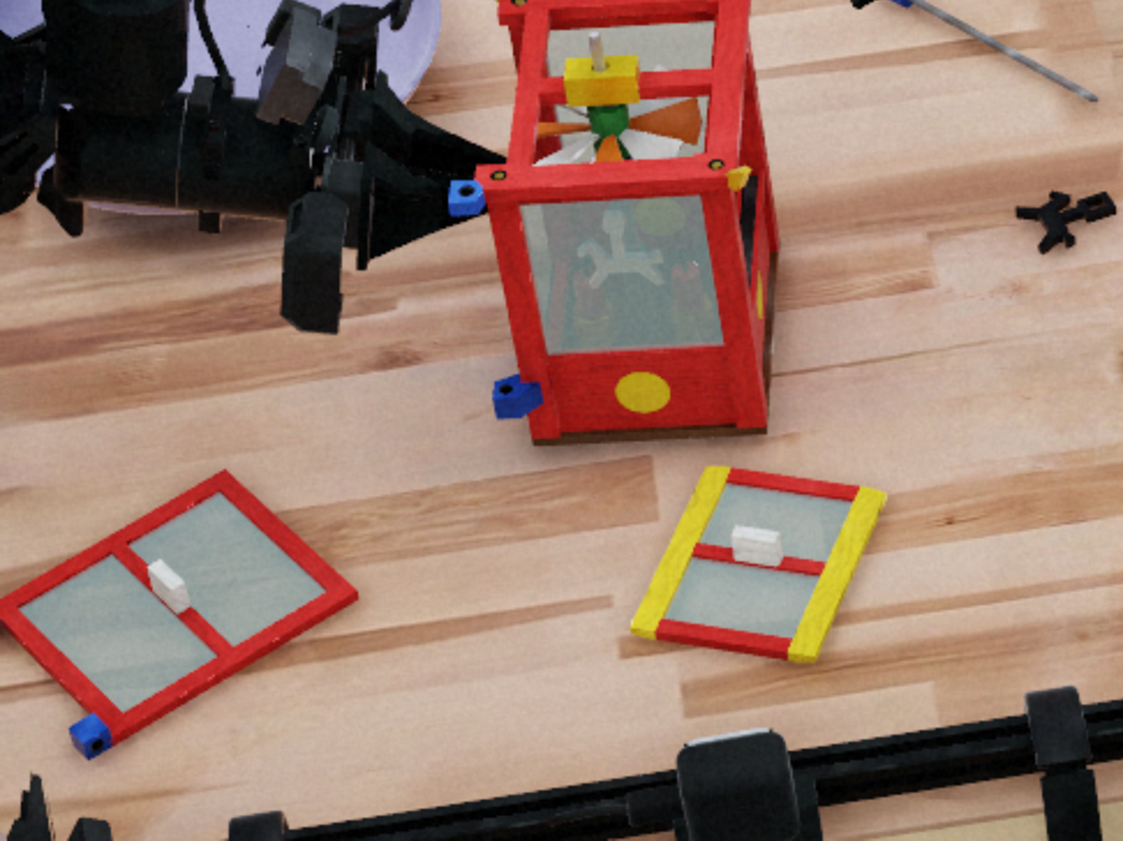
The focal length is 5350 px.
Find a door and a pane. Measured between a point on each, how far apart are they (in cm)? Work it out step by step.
Door: at (121, 661), depth ≈ 247.6 cm
Pane: at (784, 553), depth ≈ 248.8 cm
Gap in the image plane ≈ 31.1 cm
Depth gap = 248.8 - 247.6 = 1.2 cm
Straight-line distance = sqrt(gap in the image plane^2 + depth gap^2) = sqrt(31.1^2 + 1.2^2) = 31.1 cm
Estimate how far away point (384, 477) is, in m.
2.561
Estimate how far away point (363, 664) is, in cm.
246.5
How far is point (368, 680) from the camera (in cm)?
245.7
